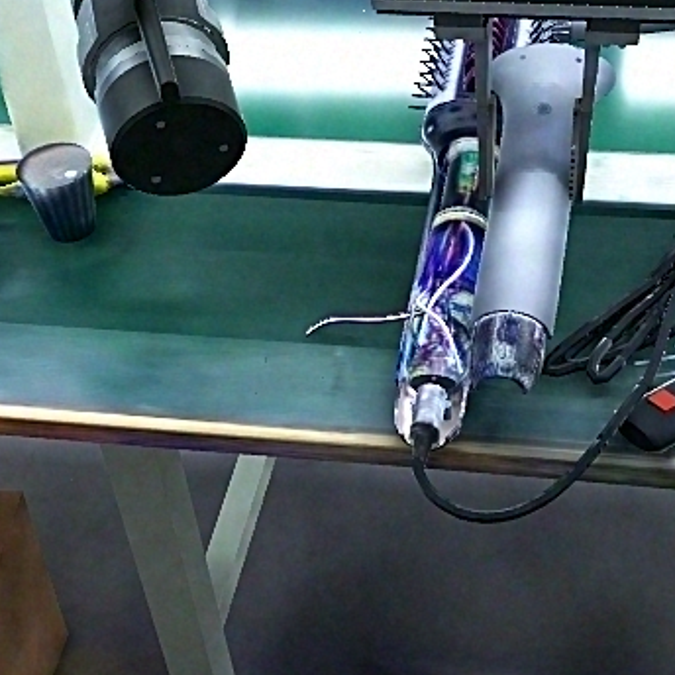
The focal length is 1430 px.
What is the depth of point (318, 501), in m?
1.71
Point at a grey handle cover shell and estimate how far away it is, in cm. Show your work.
Location: (522, 275)
Edges: (488, 214), (568, 221)
Apparent size = sqrt((568 - 488)**2 + (221 - 214)**2) = 80 px
Real size ~ 4.2 cm
Depth = focal length * real size / apparent size = 1430 * 4.2 / 80 = 75.1 cm
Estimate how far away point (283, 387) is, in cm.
79.0
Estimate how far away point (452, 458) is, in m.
0.76
